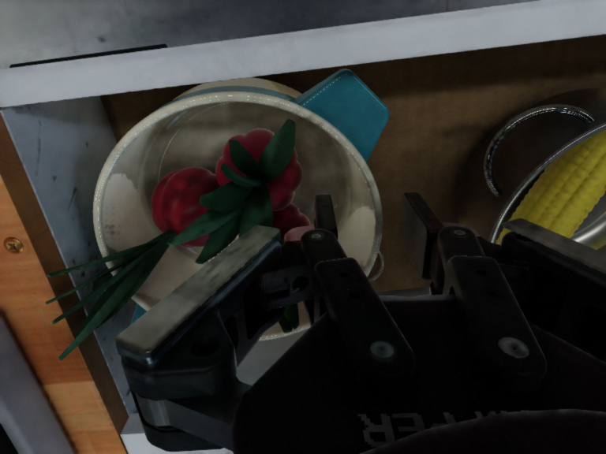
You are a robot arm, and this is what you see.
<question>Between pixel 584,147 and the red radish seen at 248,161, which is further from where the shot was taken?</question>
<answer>It's pixel 584,147.</answer>
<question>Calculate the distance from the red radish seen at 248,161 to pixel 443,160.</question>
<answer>About 123 mm, straight-line.</answer>
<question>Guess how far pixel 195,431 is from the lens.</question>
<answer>82 mm from the camera.</answer>
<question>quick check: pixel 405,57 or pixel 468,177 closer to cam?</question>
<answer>Going with pixel 405,57.</answer>
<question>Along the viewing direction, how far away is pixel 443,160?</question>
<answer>Roughly 218 mm.</answer>
